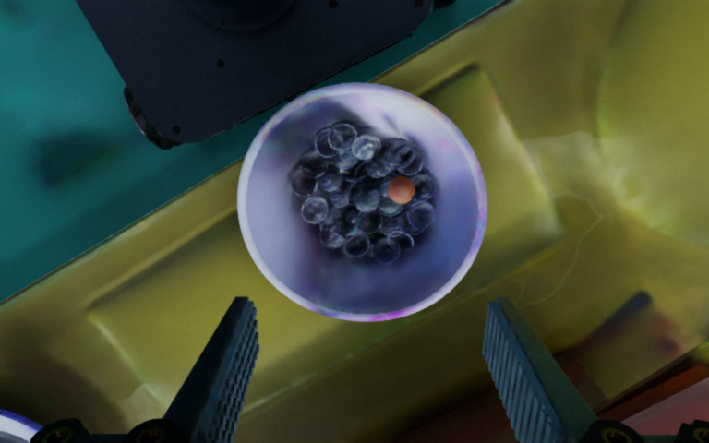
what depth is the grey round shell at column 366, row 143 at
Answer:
26.3 centimetres
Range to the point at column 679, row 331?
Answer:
31.2 centimetres
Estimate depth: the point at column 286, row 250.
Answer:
26.6 centimetres
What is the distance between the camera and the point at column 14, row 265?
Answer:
110.4 centimetres
